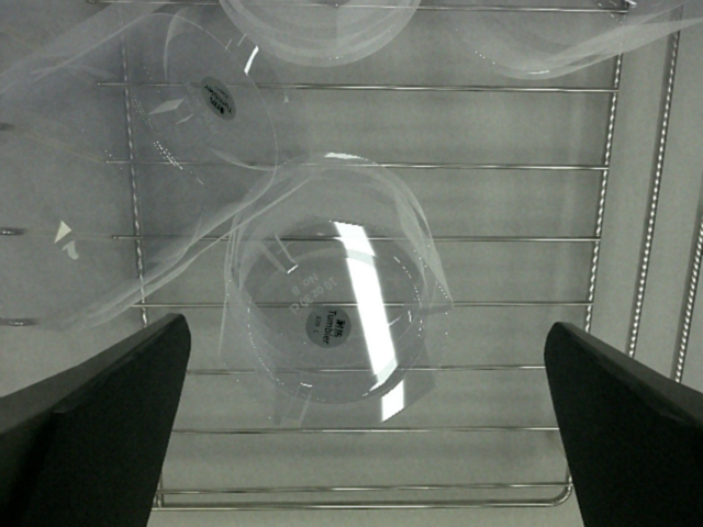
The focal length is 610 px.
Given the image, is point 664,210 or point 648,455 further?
point 664,210

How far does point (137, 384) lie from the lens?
11.6cm

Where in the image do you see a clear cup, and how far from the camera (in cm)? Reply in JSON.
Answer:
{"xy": [315, 287], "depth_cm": 16.9}

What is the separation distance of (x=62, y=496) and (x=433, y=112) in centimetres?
21.9

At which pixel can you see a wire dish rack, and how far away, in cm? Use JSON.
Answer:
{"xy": [592, 278], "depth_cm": 26.3}

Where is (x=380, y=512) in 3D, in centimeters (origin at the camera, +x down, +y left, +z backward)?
(13.0, -1.5, -31.9)

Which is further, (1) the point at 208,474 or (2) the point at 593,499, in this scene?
(1) the point at 208,474

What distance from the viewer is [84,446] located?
0.095 m

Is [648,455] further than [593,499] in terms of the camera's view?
No

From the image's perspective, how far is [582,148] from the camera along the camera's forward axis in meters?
0.273

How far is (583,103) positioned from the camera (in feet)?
0.878

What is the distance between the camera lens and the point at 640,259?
0.232 metres

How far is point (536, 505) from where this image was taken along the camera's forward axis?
0.289 meters

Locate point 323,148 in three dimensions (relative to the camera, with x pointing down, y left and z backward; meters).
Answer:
(-0.051, 0.012, -0.269)

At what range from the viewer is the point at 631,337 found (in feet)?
0.788

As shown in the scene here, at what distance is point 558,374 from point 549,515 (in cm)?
22.3

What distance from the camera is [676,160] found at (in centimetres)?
27.6

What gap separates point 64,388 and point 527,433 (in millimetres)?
261

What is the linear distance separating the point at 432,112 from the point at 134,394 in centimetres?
19.3
